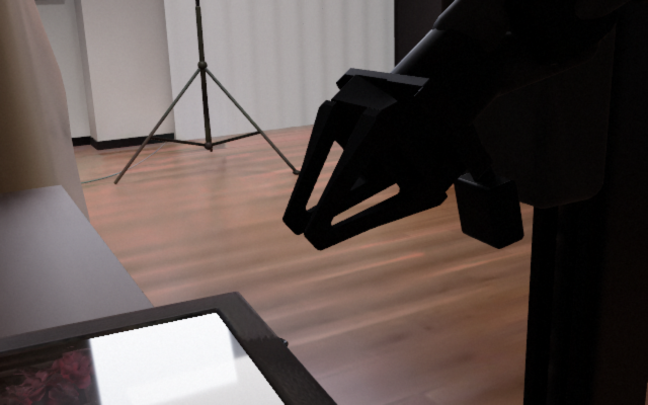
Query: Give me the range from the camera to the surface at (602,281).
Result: 0.77 metres
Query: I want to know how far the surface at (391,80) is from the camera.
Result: 0.40 metres
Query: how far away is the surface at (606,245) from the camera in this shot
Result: 0.76 metres
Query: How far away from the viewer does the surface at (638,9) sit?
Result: 0.70 metres
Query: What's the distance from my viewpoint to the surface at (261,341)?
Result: 0.39 metres
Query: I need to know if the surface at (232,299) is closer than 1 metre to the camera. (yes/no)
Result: Yes
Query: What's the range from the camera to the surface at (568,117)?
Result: 0.64 metres
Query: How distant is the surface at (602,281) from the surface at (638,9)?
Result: 0.29 metres
